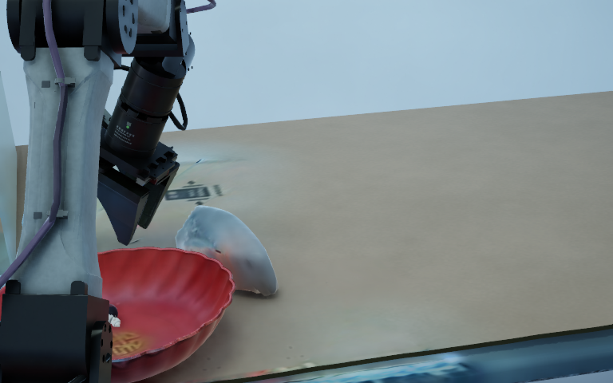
The depth at the point at (x=135, y=371) is 0.991 meters.
Of the point at (x=71, y=187) and the point at (x=148, y=51), the one with the larger depth is the point at (x=148, y=51).
The z-distance from the camera to the point at (x=187, y=37) is 1.176 meters.
Measured from the camera, the point at (x=62, y=233) is 0.854 meters away.
The depth of the point at (x=18, y=376) is 0.847 meters.
From the lens, the point at (x=167, y=25) is about 1.111 meters away.
